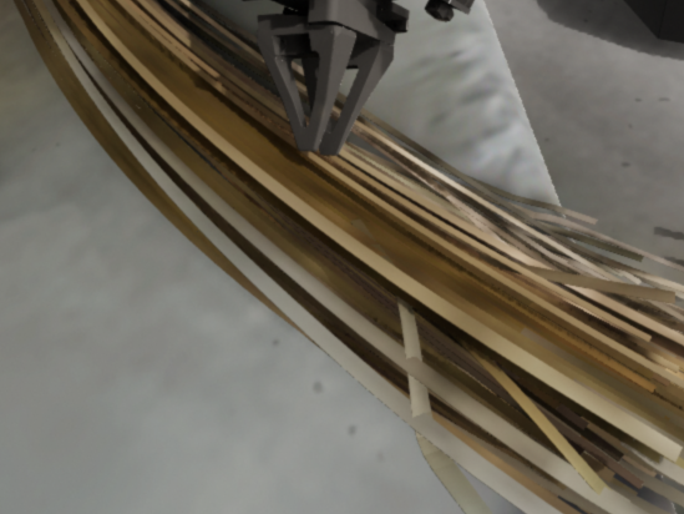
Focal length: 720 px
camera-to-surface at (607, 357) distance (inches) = 15.6
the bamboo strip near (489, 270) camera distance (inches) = 16.7
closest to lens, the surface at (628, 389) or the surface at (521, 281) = surface at (628, 389)
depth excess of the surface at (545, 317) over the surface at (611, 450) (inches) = 2.9
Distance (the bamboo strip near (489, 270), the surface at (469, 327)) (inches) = 2.5
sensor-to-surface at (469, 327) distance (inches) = 14.6
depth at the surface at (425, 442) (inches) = 13.9
